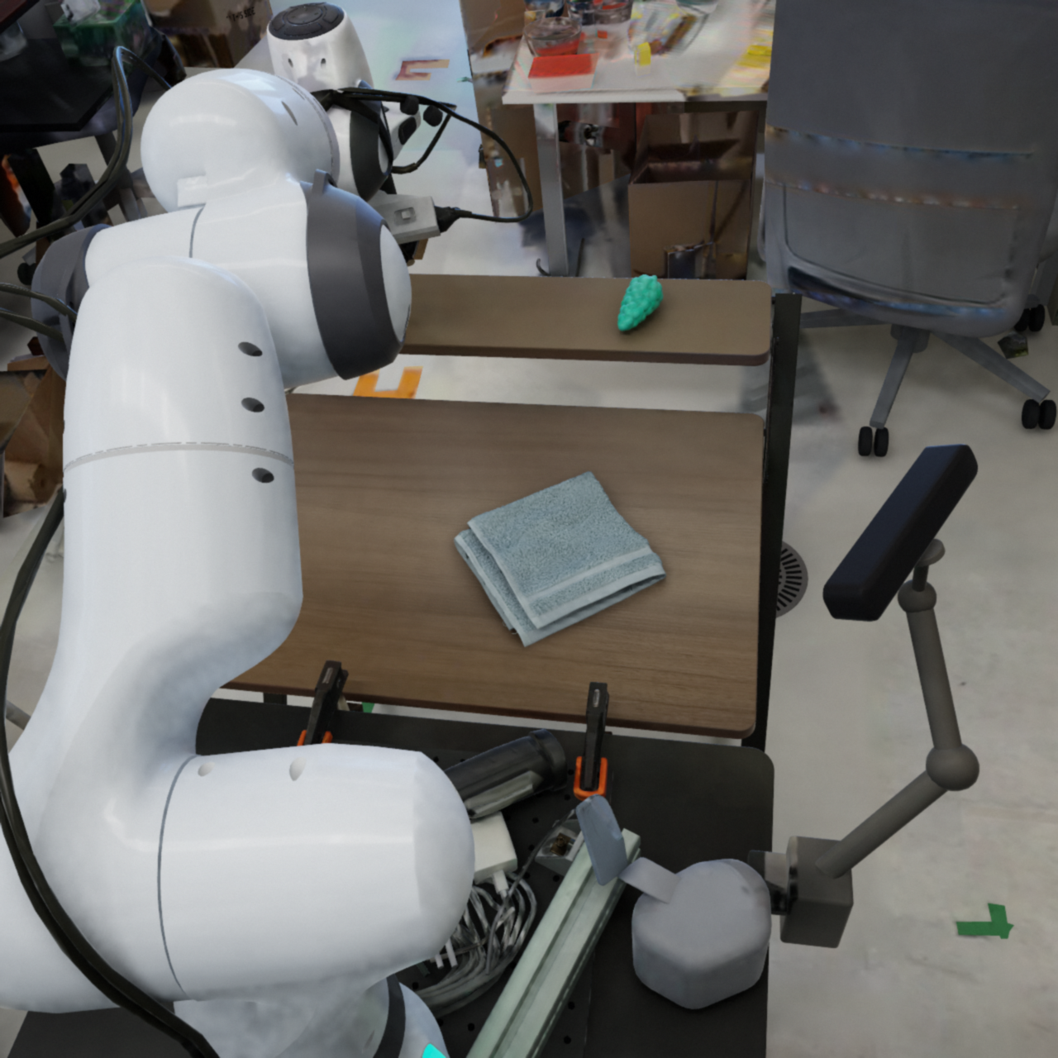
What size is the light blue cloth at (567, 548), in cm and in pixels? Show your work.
Physical span: about 17.6 cm
Edges: (484, 590), (625, 520)
Span in the image = sqrt((625 - 484)^2 + (590 - 520)^2) = 157 px
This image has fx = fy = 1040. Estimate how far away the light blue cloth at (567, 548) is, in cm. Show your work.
Depth = focal length * physical span / span in the image = 1040 * 17.6 / 157 = 116.6 cm
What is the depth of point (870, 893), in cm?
156.4
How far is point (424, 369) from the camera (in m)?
2.521
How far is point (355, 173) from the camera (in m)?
0.922
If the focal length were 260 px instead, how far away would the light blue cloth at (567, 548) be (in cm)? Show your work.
Depth = focal length * physical span / span in the image = 260 * 17.6 / 157 = 29.1 cm
